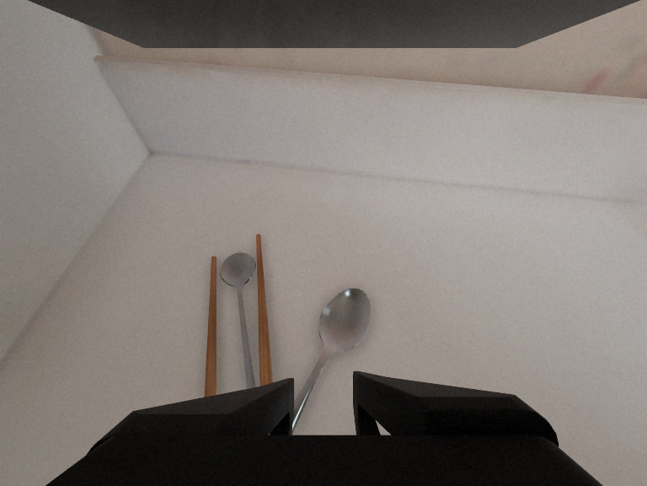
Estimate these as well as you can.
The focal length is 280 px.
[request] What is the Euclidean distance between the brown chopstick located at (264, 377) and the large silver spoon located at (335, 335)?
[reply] about 0.061 meters
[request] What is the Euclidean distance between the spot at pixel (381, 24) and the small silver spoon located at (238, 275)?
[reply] about 0.245 meters
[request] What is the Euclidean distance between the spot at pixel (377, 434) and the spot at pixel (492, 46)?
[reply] about 0.106 meters
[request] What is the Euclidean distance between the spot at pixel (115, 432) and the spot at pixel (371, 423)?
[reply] about 0.081 meters
